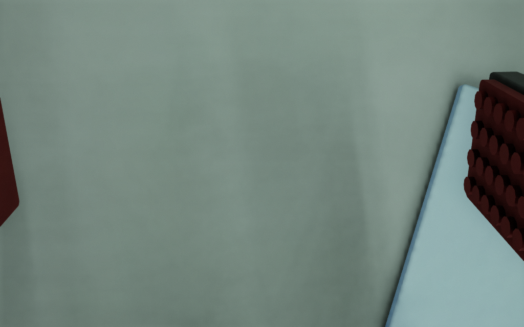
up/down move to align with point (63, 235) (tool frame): 4.0 centimeters down
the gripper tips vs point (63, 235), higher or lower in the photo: higher
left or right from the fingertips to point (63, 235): left
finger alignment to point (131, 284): 3.0 centimeters left, 5.2 centimeters down
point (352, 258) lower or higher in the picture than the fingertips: lower
